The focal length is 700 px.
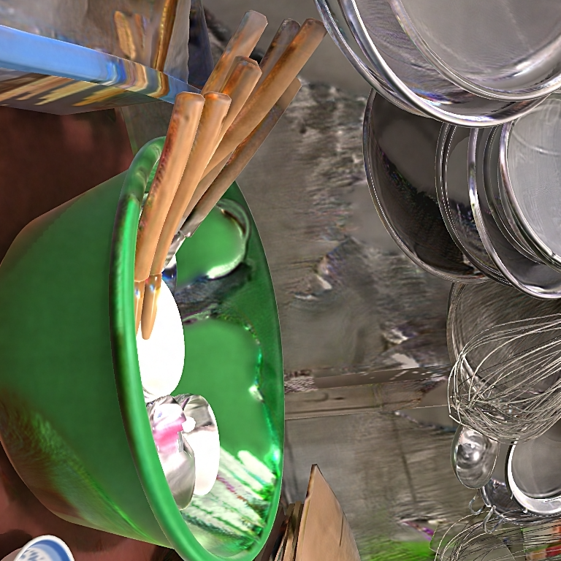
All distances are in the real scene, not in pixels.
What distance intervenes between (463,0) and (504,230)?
0.15 meters

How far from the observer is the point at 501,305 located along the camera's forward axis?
611mm

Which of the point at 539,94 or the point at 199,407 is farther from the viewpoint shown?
the point at 199,407

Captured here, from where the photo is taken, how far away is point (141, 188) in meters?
0.46

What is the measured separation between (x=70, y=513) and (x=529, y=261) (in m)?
0.38

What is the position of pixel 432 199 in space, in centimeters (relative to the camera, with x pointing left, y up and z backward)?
(-12.7, 6.8, -58.3)

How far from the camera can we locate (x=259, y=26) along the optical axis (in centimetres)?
47.5

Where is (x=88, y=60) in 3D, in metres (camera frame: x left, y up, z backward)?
(0.117, 0.134, -0.424)

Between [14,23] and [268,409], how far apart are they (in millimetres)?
437

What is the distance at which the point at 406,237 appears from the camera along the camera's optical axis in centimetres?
55.3

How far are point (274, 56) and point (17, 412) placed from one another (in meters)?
0.34

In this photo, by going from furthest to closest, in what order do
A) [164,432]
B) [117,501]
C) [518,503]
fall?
[518,503] > [164,432] > [117,501]

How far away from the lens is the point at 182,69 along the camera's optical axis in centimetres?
59.2

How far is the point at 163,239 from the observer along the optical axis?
1.558 feet

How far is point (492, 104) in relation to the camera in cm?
44.6

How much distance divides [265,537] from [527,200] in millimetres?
347

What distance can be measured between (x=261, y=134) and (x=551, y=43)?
0.830ft

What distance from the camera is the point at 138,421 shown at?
1.349 feet

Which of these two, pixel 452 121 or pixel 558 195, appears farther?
pixel 558 195

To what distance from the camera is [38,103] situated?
1.889ft

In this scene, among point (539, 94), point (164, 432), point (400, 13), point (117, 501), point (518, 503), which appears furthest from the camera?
point (518, 503)

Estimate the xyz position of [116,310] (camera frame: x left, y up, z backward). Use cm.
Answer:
(9.8, -1.8, -41.6)

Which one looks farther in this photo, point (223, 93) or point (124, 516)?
point (124, 516)
